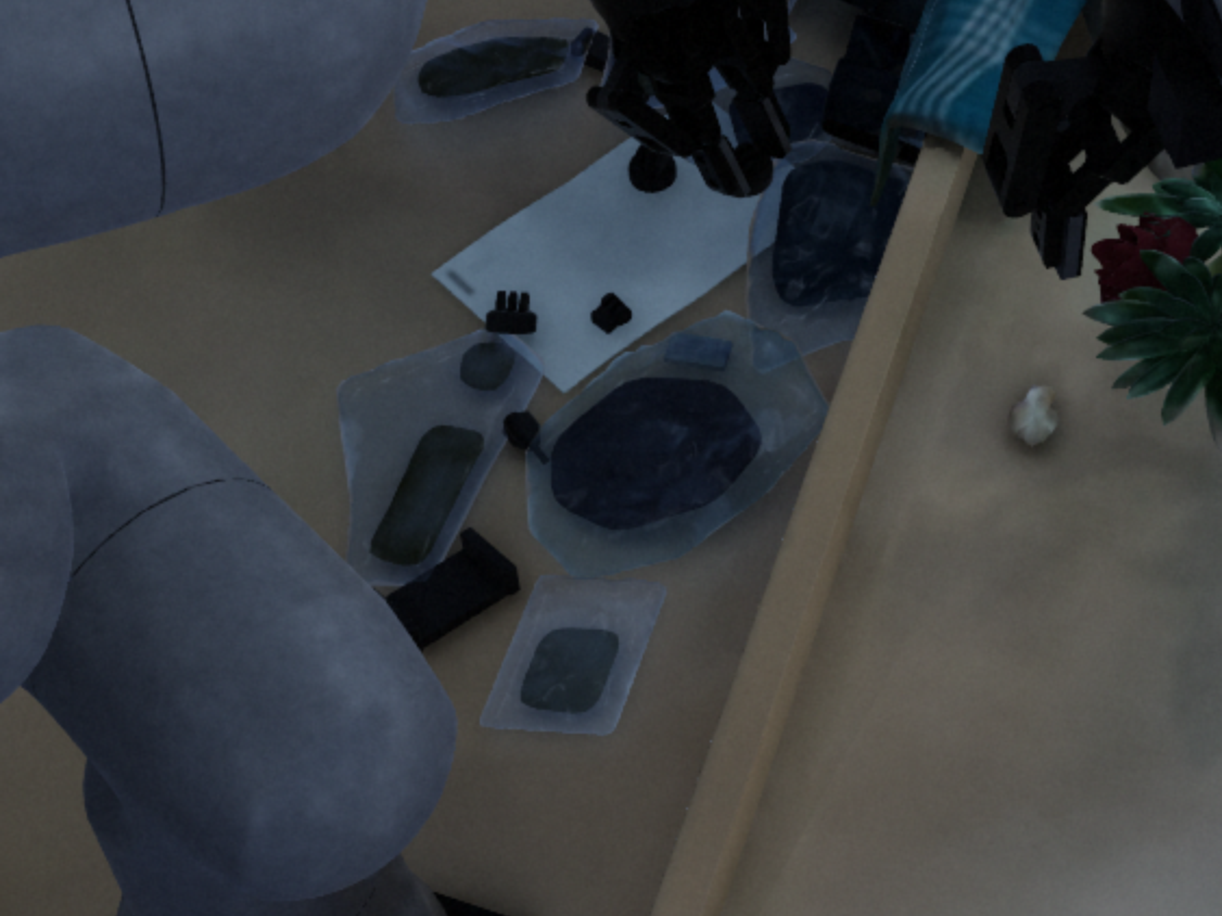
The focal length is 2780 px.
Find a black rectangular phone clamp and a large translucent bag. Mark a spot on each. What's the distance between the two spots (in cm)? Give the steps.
Black rectangular phone clamp: at (463, 595), depth ≈ 139.1 cm
Large translucent bag: at (684, 461), depth ≈ 141.4 cm
Offset in the image plane ≈ 12.8 cm
Depth offset = 141.4 − 139.1 = 2.3 cm
Straight-line distance = √(offset in the image plane² + depth offset²) = √(12.8² + 2.3²) = 13.0 cm
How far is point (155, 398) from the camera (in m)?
1.00
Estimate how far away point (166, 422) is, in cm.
99.0
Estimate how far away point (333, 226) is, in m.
1.55
